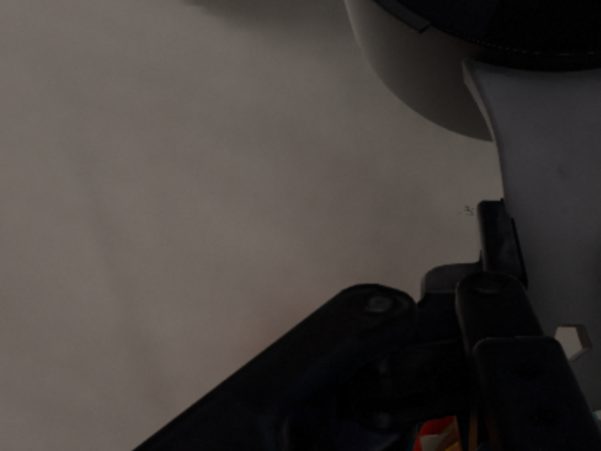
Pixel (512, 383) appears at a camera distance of 0.091 m.
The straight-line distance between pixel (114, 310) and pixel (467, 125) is 0.210 m.
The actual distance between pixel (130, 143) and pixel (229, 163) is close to 0.045 m.
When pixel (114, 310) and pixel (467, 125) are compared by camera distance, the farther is pixel (114, 310).
